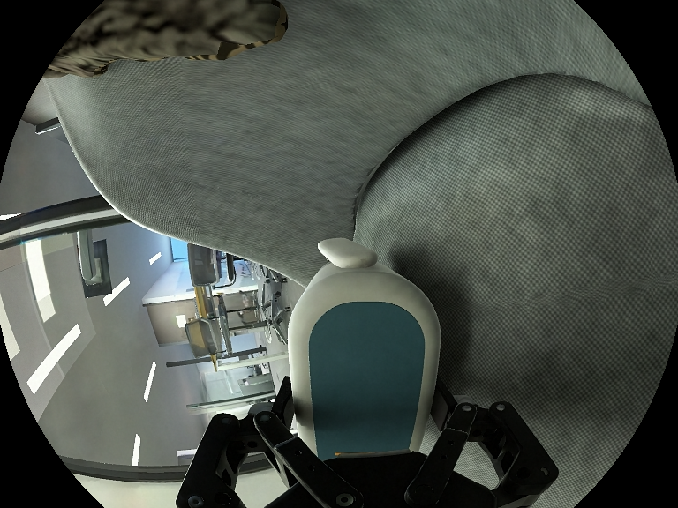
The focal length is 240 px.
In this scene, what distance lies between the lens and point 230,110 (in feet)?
0.47

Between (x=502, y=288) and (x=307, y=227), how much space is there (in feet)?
0.73

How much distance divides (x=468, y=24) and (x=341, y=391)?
20.1 centimetres

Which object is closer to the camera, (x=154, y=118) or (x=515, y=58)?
(x=515, y=58)

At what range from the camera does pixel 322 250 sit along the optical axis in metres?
0.18

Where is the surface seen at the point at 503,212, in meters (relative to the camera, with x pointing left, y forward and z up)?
(-0.098, 0.117, 0.024)

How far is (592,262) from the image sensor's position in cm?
6.9

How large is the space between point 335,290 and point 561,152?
0.477 feet

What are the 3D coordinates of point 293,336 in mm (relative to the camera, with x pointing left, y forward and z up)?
(22, 111, -40)

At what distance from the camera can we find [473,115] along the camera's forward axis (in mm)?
131

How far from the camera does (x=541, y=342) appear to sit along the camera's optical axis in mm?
90

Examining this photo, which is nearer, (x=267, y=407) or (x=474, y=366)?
(x=267, y=407)

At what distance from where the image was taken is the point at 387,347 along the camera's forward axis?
106 millimetres

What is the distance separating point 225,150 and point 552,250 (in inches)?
9.83

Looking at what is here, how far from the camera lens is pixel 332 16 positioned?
79 mm

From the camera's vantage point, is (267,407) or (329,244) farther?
(329,244)

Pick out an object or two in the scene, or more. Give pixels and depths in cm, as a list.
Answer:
- headset [370, 367]: 10.6 cm

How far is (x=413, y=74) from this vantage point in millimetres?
112
